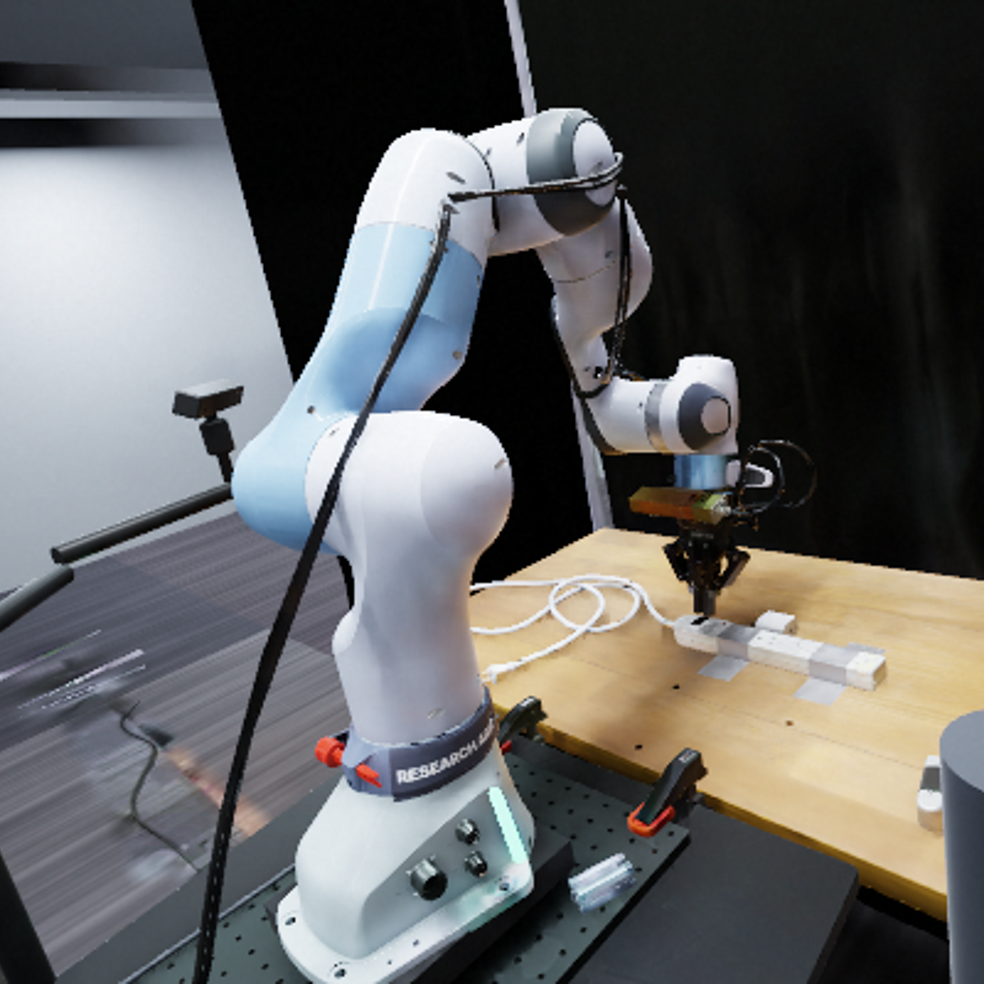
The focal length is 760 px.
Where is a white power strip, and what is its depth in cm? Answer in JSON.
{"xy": [761, 653], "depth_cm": 99.3}
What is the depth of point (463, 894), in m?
0.601
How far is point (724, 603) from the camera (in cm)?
119.1
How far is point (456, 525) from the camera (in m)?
0.498
